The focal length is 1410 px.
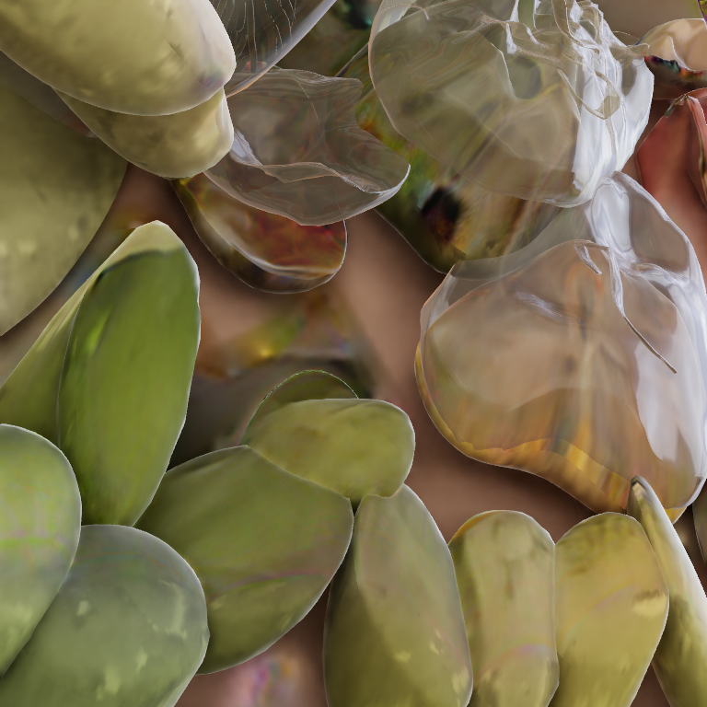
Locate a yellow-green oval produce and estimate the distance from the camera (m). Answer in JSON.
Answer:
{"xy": [606, 652], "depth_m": 1.085}

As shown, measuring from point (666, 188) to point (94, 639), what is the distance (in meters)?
0.74

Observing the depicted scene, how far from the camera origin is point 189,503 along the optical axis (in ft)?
3.54

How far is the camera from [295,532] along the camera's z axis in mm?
1054

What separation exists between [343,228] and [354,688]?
16.43 inches

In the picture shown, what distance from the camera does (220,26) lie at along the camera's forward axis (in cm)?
101.1

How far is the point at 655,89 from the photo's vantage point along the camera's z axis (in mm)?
1394

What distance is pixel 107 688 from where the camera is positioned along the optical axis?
905 mm

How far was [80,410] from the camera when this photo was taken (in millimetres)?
1010

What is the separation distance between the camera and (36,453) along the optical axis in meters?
0.98

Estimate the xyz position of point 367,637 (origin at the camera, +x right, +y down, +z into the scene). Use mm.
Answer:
(10, 207, 1026)

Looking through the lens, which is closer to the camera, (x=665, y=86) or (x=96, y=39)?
(x=96, y=39)

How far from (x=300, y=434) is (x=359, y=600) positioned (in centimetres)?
15.6

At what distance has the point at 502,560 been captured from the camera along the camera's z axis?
1.13m

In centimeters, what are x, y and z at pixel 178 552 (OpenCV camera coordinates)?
(-12.9, 14.7, 103.7)

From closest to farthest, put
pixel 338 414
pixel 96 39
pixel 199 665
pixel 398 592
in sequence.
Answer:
pixel 96 39 < pixel 199 665 < pixel 398 592 < pixel 338 414

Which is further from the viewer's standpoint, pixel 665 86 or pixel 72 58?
pixel 665 86

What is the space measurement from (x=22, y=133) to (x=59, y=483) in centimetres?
32.8
